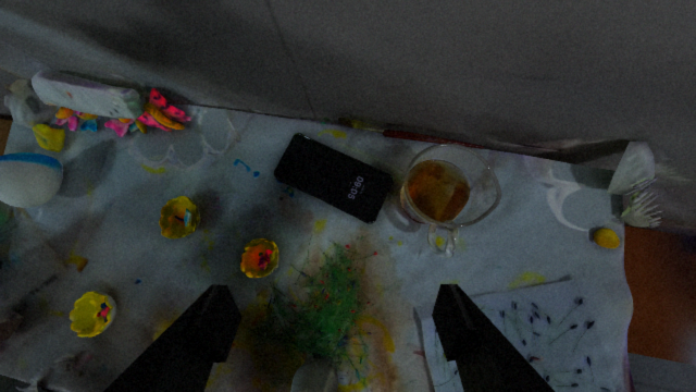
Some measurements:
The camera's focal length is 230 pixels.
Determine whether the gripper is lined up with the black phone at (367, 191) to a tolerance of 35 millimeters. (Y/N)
N
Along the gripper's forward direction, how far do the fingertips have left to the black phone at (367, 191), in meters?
0.189 meters
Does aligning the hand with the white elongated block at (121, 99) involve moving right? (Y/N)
N
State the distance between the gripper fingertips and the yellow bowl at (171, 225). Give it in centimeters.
32.7 centimeters
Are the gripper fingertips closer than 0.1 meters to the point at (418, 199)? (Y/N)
N
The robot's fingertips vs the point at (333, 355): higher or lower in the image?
higher
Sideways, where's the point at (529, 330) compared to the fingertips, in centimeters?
right: 23.2 centimeters
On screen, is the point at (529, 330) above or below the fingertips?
below
